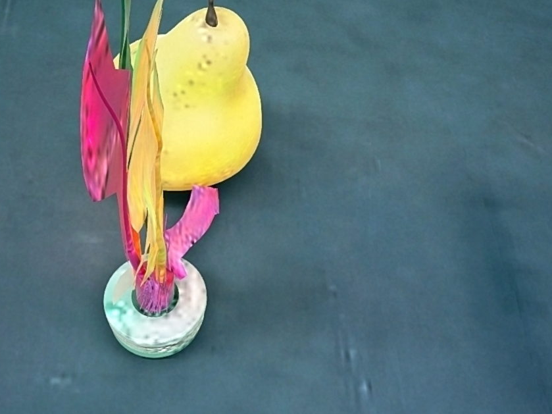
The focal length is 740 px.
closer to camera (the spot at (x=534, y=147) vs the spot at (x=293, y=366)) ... The spot at (x=293, y=366).
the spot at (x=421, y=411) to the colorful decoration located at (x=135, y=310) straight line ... 12.5cm.
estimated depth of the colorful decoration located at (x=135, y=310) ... 29.5cm.
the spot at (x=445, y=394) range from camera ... 31.4cm.
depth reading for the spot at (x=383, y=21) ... 43.0cm.
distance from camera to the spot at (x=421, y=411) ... 30.9cm.
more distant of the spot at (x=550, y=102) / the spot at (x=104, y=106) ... The spot at (x=550, y=102).
